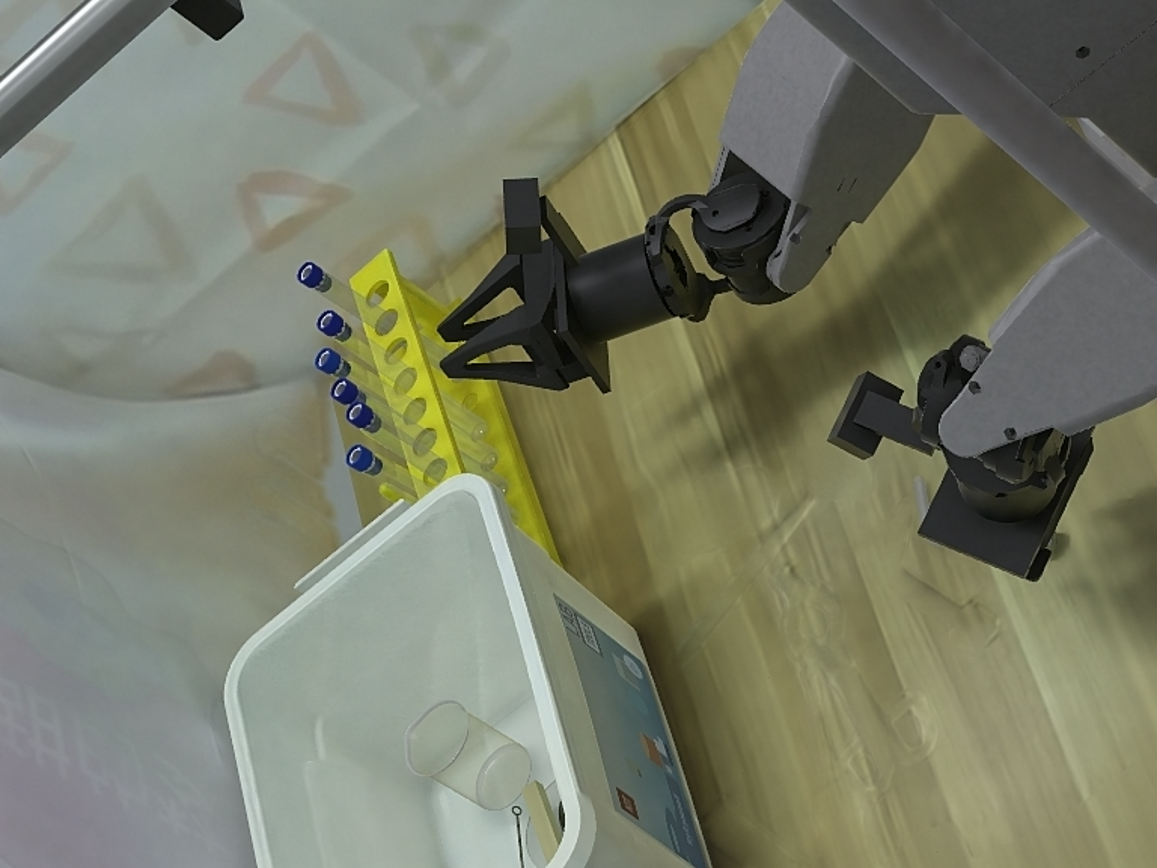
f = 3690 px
distance between the clear beaker located at (434, 749) and the blue capped test tube located at (425, 458): 0.2 meters
